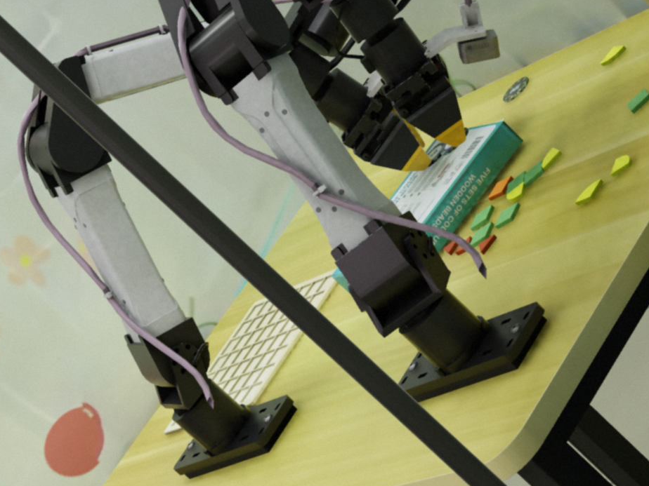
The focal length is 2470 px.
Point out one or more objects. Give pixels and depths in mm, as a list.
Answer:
- teal game box (459, 206): 2726 mm

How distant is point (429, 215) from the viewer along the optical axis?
2.715 metres

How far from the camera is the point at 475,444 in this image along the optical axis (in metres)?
2.242

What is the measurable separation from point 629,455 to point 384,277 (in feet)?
3.783

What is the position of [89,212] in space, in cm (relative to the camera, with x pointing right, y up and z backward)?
(-25.5, 3.4, -268.2)

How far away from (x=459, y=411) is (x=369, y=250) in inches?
6.85

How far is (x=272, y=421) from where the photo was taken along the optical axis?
2675 mm

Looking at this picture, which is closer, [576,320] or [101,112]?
[101,112]

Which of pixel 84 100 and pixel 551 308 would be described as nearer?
pixel 84 100

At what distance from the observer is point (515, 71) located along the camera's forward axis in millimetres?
2997

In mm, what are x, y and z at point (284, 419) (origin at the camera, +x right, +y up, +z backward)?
(-43, -193, -2694)

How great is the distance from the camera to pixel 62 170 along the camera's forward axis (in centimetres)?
266.4

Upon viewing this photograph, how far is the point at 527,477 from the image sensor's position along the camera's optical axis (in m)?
2.273

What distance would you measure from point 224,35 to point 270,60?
5.0cm

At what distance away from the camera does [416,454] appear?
7.673 ft

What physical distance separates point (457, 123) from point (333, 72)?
0.257 meters

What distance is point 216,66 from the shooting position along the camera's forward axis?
93.32 inches

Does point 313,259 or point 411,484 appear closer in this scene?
point 411,484
